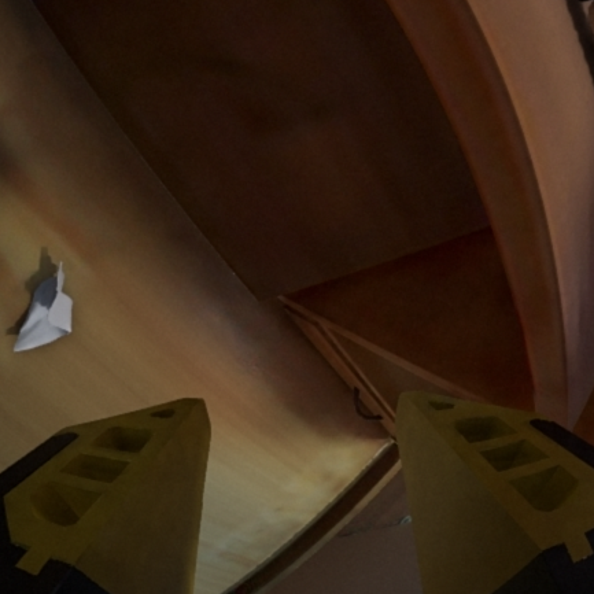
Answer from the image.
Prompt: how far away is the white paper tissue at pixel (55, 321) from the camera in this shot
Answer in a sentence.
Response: The white paper tissue at pixel (55, 321) has a depth from the camera of 8.4 inches.

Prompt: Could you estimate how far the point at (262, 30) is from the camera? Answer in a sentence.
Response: From the lens, the point at (262, 30) is about 6.6 inches away.

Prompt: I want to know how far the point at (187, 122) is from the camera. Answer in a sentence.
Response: The distance from the camera to the point at (187, 122) is 8.6 inches.

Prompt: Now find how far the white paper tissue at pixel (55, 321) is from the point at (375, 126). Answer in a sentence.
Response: The white paper tissue at pixel (55, 321) lies at a distance from the point at (375, 126) of about 9.5 inches.

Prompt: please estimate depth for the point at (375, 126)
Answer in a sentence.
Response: The distance between the lens and the point at (375, 126) is 7.6 inches.

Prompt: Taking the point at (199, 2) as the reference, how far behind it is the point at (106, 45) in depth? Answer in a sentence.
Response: Compared with the point at (199, 2), the point at (106, 45) is farther from the lens by 1.1 inches.

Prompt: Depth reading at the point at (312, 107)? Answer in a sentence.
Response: From the viewpoint of this photo, the point at (312, 107) is 7.7 inches away.

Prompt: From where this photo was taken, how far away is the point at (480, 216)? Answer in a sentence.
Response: As far as I can tell, the point at (480, 216) is 8.5 inches from the camera.

